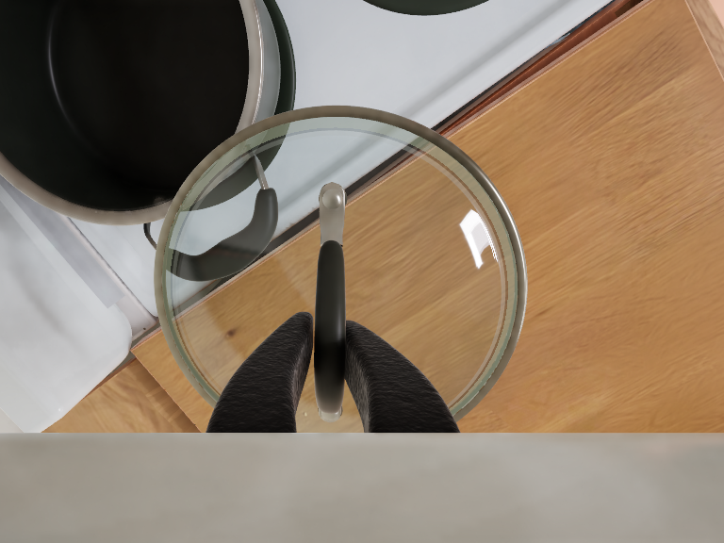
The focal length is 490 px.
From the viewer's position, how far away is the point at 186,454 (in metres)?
0.086

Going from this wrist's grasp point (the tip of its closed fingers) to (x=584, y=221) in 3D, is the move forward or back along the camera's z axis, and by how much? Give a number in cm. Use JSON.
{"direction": "forward", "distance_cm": 15.7}

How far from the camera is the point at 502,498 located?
0.264 feet

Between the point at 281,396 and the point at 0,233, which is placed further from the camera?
the point at 0,233

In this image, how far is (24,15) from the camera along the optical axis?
28.9 centimetres

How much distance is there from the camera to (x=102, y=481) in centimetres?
7.8

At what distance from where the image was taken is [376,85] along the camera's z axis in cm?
34.8

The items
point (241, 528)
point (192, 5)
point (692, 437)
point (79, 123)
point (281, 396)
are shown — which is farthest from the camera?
point (79, 123)

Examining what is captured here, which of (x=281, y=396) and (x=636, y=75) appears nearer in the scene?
(x=281, y=396)

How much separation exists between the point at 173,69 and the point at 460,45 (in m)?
0.196

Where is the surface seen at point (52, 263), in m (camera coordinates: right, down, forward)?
(-0.242, -0.006, 0.360)

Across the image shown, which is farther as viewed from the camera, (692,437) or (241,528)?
(692,437)

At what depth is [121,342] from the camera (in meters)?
0.380

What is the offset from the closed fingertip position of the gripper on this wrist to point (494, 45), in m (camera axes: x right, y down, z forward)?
(0.102, -0.179, 0.140)

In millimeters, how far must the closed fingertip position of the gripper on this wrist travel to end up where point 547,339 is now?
235

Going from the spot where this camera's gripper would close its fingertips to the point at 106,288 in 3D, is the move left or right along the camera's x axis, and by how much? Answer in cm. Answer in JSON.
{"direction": "left", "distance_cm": 20.0}

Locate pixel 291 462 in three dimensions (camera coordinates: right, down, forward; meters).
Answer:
(-0.013, 0.034, 0.086)

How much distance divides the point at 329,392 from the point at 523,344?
0.787 feet

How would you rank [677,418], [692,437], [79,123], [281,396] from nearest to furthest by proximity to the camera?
[692,437], [281,396], [79,123], [677,418]

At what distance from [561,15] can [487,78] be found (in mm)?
56

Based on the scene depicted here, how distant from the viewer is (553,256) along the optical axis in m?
0.361

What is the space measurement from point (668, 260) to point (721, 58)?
139 millimetres

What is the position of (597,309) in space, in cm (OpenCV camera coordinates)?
(16.8, 2.8, 37.2)

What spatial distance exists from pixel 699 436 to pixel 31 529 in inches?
4.73

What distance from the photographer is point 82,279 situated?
0.376 meters

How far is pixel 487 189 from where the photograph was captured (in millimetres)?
214

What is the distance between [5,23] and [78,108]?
0.218ft
